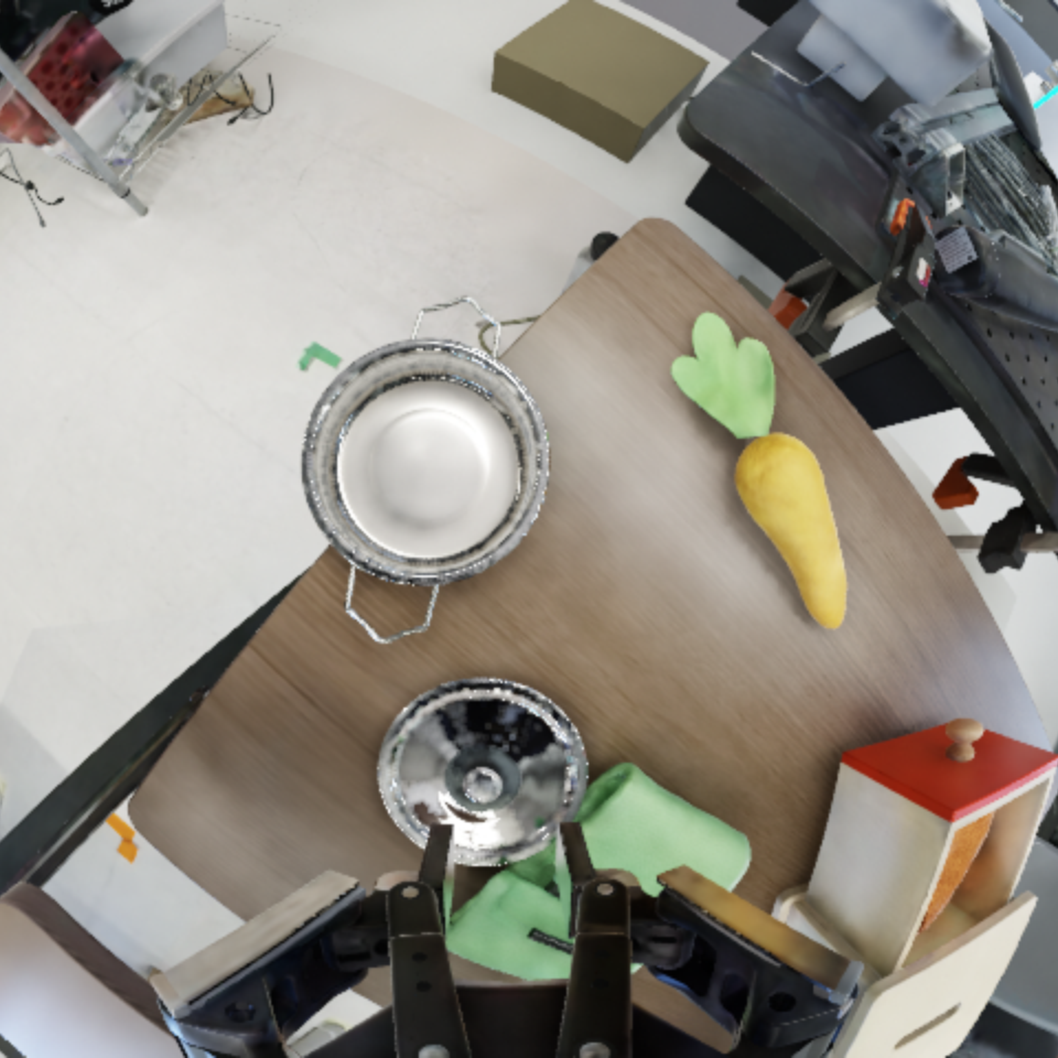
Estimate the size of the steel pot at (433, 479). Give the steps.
True size ≈ 9.8 cm
Edges: (335, 546), (515, 377)
Size in pixels = √((515 − 335)² + (546 − 377)²) = 247 px
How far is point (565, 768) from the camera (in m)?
0.236
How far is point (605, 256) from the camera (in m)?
0.245
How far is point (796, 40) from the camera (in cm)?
25.5
